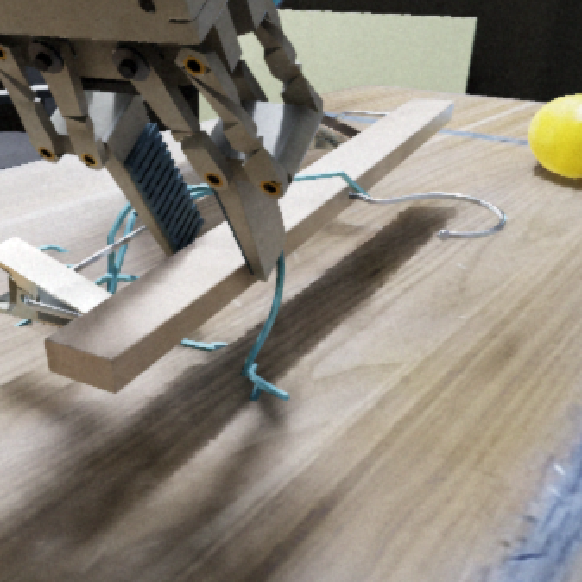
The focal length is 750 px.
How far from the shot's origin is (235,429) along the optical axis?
0.849 feet

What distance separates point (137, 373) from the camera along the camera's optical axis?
222mm

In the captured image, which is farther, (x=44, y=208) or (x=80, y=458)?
(x=44, y=208)

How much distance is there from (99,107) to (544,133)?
0.42 meters

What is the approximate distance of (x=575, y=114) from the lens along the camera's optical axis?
562 millimetres

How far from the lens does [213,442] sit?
250mm

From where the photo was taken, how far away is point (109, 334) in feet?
0.73

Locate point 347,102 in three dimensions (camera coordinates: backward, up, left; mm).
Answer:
(-880, 211, -60)

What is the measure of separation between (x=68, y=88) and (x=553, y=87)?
6.641ft

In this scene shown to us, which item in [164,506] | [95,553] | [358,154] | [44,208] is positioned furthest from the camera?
[44,208]

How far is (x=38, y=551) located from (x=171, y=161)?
14.0 cm

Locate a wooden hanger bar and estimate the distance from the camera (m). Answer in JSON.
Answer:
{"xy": [137, 313], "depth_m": 0.235}

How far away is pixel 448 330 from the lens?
0.34 meters

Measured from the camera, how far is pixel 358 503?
22.6cm

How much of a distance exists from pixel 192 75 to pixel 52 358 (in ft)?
0.31

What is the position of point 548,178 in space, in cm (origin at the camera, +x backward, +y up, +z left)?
(-59.0, 8.1, -18.8)

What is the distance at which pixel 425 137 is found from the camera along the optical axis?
0.45 metres

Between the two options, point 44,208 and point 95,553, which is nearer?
point 95,553
